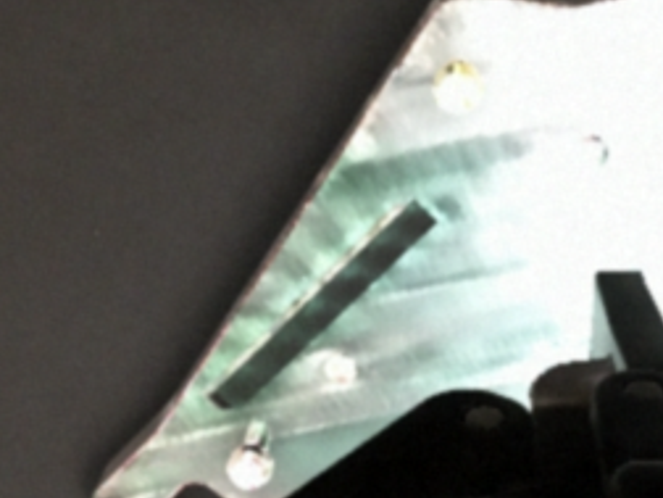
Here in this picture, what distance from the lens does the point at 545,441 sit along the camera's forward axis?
124 mm

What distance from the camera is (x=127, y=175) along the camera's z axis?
0.36 metres

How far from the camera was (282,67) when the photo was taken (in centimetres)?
33.9

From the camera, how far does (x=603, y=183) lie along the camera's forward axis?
32.2 cm

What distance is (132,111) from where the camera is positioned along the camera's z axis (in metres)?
0.35

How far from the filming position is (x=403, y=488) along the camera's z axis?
0.351 ft

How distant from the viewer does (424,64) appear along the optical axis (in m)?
0.31

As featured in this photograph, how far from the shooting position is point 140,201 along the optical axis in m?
0.36

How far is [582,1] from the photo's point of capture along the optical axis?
31.0 cm
